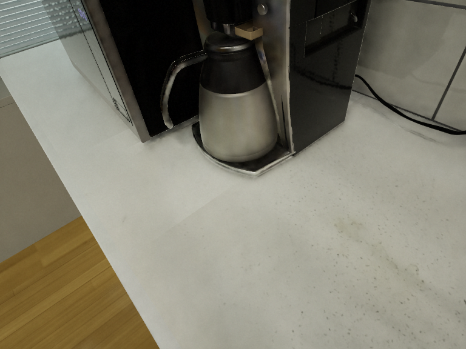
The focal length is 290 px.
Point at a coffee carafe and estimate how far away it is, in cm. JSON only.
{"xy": [244, 111], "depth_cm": 46.7}
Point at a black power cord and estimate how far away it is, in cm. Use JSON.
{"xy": [419, 122], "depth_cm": 52.5}
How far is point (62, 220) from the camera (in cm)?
155.4
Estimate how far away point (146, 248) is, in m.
0.439
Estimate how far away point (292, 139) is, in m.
0.509
